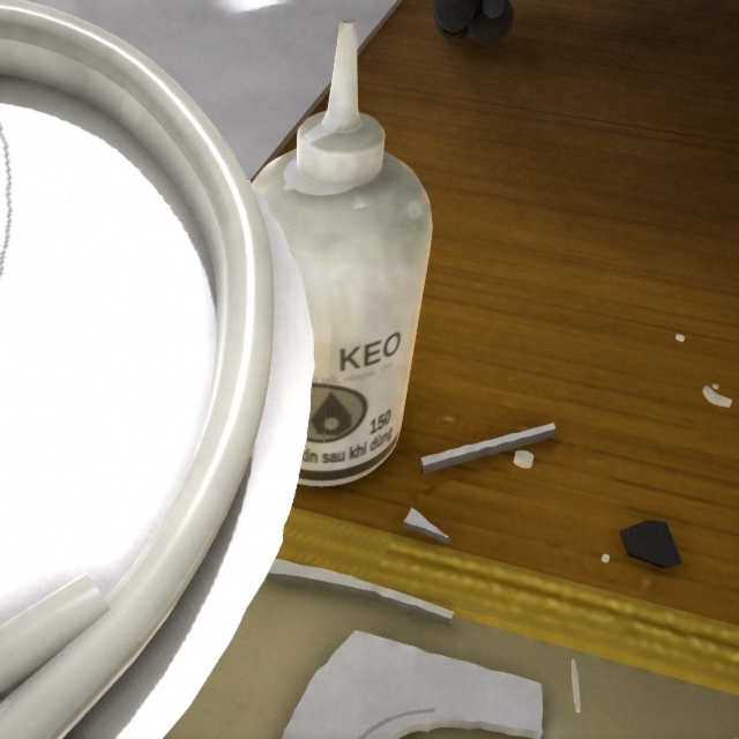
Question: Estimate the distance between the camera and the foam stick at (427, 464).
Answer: 265 mm.

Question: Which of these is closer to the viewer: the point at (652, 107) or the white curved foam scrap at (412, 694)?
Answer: The white curved foam scrap at (412, 694).

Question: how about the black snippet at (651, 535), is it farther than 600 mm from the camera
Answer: No.

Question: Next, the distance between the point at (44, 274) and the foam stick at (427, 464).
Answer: 175 mm.

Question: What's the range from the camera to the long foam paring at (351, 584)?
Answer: 236 mm.

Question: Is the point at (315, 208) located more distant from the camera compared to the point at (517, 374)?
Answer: No.

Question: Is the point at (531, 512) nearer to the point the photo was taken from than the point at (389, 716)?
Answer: No.

